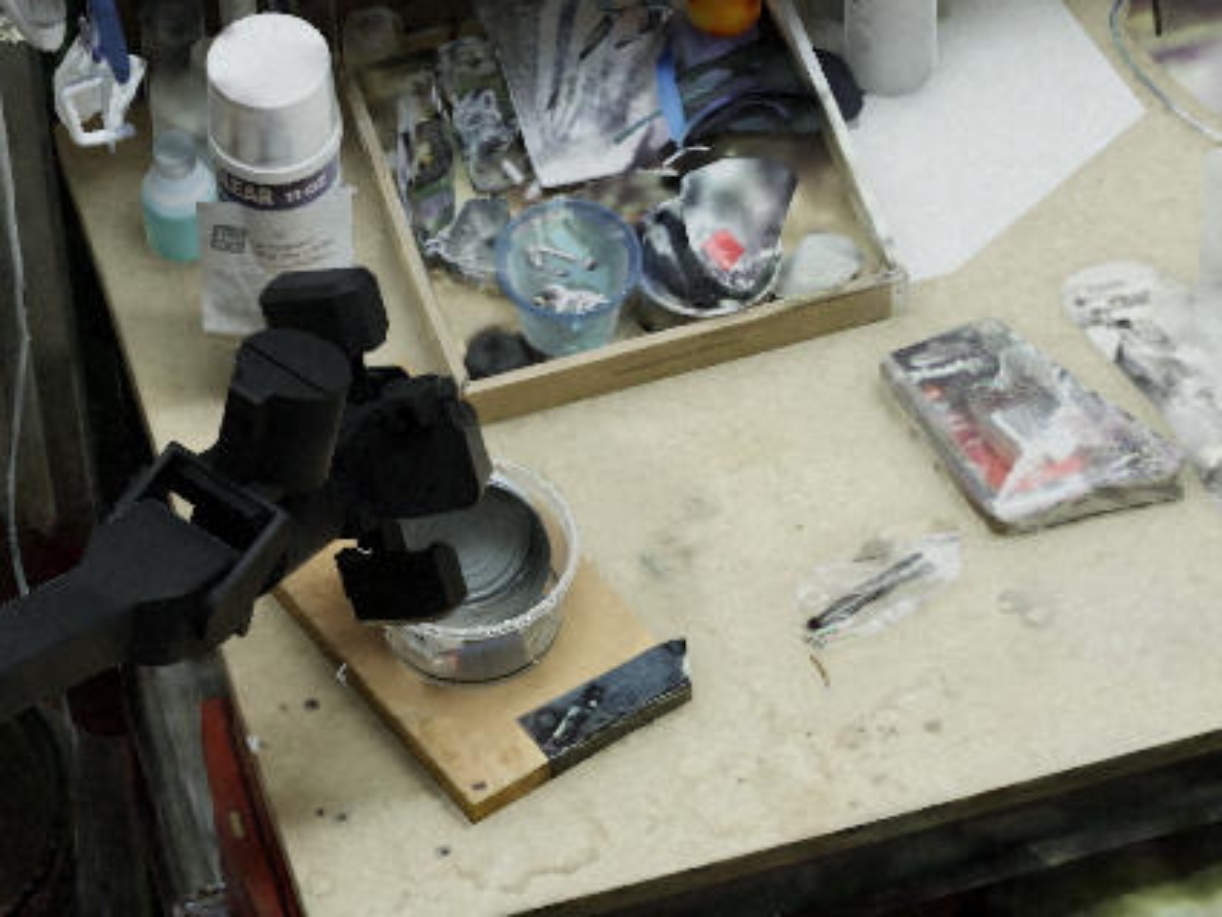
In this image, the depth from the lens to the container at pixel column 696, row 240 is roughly 14.0 feet.
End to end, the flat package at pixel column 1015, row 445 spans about 0.5 feet.
